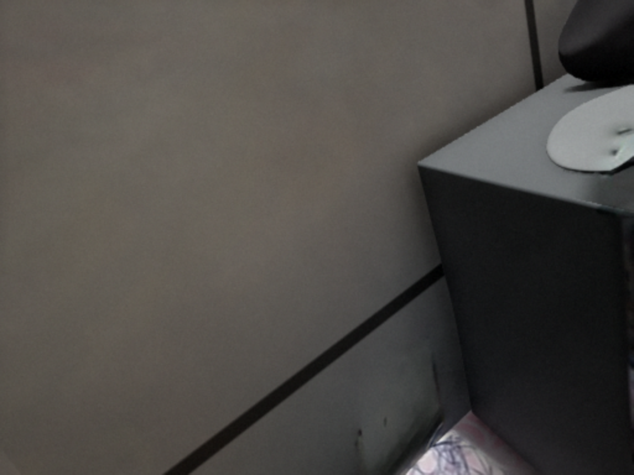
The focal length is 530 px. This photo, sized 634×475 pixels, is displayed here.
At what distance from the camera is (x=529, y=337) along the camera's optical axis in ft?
0.74

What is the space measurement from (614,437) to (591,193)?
94mm

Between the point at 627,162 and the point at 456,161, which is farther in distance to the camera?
the point at 456,161

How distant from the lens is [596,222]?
169mm

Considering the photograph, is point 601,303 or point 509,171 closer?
point 601,303

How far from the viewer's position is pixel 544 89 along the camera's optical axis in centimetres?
29.3

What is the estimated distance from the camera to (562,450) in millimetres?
234

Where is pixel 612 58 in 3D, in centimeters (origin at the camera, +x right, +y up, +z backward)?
(14.3, 8.7, -25.7)

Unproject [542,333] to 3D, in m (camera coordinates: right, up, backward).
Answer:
(0.092, -0.039, -0.216)

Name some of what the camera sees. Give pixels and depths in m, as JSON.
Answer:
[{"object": "white offcut", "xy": [591, 134], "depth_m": 0.209}]

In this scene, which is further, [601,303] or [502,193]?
[502,193]

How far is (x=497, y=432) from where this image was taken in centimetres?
28.8

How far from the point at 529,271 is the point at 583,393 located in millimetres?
51

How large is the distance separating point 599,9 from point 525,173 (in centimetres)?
11.5

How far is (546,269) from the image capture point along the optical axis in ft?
0.66

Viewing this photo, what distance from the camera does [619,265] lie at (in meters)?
0.17

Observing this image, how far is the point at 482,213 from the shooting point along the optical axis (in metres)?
0.22

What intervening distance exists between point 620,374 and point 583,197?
63 mm
